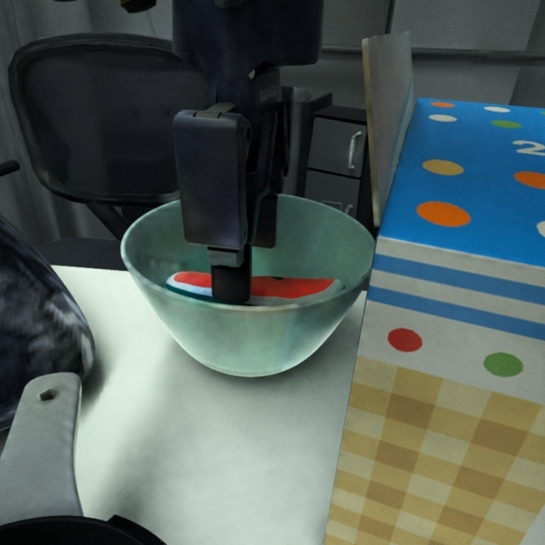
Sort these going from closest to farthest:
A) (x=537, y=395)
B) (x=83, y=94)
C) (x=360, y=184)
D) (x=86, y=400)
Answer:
(x=537, y=395)
(x=86, y=400)
(x=83, y=94)
(x=360, y=184)

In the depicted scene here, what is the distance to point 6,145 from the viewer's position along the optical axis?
3.730ft

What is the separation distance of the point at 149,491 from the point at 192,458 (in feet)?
0.090

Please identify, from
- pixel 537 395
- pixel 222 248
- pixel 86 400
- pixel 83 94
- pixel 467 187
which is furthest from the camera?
pixel 83 94

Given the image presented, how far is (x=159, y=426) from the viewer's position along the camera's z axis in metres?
0.254

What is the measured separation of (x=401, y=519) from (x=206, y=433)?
0.121 meters

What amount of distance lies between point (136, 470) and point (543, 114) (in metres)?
0.323

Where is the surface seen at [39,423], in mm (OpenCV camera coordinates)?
(-89, 58, 162)

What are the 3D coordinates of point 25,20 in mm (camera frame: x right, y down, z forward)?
(-739, -754, 1266)

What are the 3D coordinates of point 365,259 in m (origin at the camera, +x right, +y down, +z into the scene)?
(0.062, -0.009, 0.279)

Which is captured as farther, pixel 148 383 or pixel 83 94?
pixel 83 94

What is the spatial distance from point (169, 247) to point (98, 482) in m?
0.162

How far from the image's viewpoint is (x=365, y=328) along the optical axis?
132mm

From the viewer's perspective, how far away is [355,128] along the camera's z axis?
146.2 cm

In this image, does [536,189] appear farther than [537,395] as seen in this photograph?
Yes

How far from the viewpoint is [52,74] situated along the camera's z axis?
3.277 feet

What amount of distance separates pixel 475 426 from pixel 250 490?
13.2cm

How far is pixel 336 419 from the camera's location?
0.263 metres

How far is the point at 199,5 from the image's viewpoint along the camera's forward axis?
17.7 cm

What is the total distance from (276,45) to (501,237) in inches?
4.92

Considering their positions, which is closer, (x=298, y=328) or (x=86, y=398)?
(x=298, y=328)

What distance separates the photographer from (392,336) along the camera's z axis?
0.130m

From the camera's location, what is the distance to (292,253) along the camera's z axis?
1.144ft
